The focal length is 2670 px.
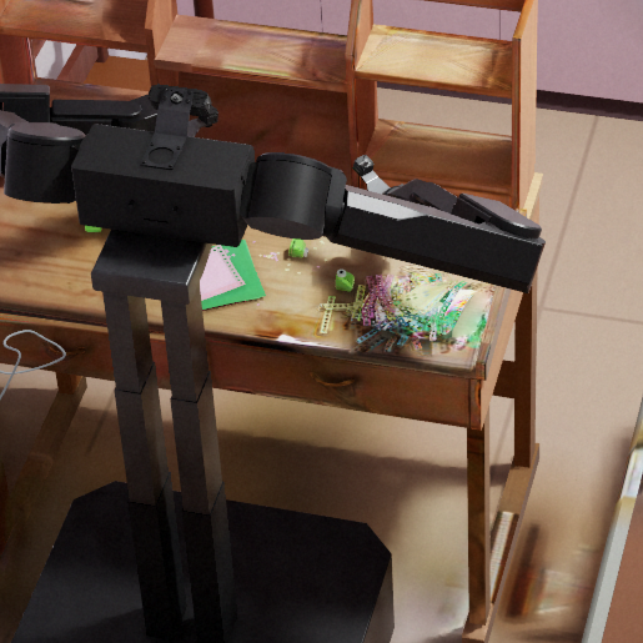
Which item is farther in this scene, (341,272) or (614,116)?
(614,116)

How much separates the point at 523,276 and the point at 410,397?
440 millimetres

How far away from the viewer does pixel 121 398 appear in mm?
4271

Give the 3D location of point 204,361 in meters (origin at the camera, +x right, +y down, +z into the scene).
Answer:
(-0.187, 0.064, 4.244)

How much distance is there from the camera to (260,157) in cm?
407.0

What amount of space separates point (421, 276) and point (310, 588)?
606 mm

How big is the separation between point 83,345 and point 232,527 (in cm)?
49.5

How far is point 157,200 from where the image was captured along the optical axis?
4071 millimetres

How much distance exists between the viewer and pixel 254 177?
4068 mm

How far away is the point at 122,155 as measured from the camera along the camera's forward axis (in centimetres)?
408.7

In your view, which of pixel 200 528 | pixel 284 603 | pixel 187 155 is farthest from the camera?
pixel 284 603

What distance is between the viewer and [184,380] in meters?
4.206

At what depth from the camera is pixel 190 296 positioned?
4.065 meters

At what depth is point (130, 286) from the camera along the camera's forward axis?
4074 mm

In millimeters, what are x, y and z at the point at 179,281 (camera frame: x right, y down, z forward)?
(-216, -61, 4048)

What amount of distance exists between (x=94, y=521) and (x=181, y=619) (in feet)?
0.965

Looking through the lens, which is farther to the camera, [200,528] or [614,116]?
[614,116]
